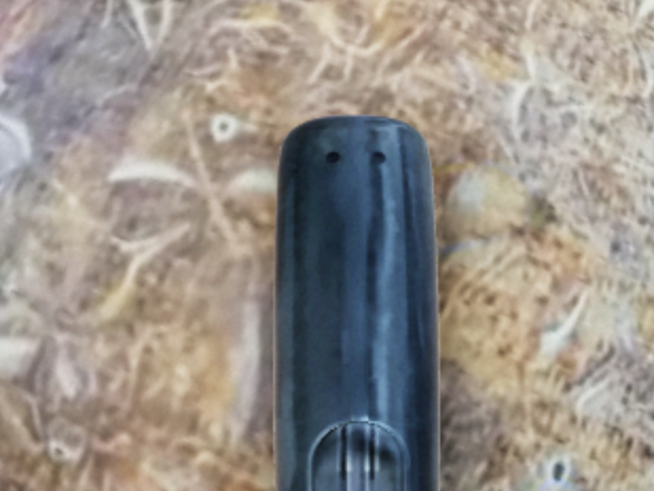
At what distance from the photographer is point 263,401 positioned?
16.8cm

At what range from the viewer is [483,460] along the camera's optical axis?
16.3cm

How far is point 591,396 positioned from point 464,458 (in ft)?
0.15

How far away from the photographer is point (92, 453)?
16.6cm

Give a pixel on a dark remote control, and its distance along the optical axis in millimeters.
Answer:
[339, 371], 144 millimeters

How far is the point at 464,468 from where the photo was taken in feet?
0.53

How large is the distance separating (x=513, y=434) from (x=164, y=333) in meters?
0.11

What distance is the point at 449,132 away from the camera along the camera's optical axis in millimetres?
186

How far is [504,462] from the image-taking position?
6.40 inches

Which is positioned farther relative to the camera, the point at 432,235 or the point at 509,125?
the point at 509,125

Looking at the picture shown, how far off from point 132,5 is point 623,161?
0.596ft

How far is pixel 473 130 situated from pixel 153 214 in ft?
0.34

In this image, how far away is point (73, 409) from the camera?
0.17 m

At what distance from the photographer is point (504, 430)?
6.49 inches

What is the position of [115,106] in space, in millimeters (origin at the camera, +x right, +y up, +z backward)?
(-72, 49, -192)

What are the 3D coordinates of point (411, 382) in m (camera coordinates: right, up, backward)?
(0.021, -0.034, -0.145)
